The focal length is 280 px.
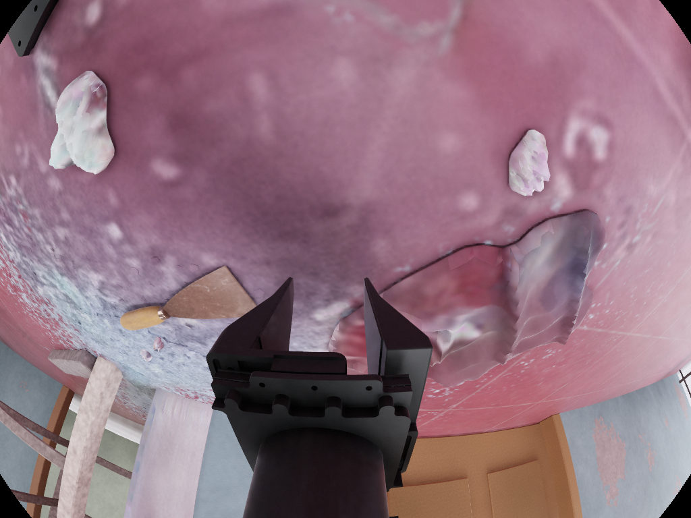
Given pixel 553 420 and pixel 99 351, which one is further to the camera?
pixel 553 420

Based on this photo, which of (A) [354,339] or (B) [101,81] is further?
(A) [354,339]

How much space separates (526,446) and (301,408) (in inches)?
42.53

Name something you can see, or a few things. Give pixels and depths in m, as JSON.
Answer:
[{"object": "white irregular chunk", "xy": [88, 118], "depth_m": 0.127}, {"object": "pale wooden plank", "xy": [102, 377], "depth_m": 0.429}, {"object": "brown metal scraper", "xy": [219, 297], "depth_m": 0.269}]

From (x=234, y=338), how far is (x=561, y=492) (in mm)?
1201

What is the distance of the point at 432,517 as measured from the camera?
48.8 cm

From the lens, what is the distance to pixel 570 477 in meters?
0.535

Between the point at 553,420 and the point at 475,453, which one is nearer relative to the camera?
the point at 475,453

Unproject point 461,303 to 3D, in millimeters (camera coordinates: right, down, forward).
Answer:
(111, 42, 251)

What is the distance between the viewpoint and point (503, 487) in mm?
564

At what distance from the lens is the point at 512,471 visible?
0.609m

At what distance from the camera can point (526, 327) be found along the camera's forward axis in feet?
0.894

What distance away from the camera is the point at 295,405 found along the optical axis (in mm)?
99

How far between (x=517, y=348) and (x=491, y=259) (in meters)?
0.183

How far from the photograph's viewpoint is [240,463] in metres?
0.469

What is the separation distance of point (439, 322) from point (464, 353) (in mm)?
89

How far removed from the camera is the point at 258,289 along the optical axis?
0.265m

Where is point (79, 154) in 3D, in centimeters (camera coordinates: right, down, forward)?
(-21.5, -8.4, 14.2)
